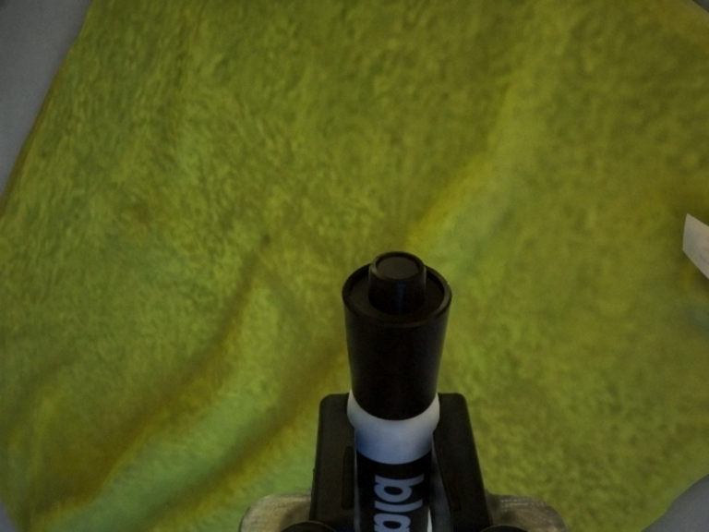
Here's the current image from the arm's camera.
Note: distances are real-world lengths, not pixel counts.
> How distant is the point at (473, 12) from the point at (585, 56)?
4.0 centimeters
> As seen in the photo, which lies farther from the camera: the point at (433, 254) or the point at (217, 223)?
the point at (217, 223)
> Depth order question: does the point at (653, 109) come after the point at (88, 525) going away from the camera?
no
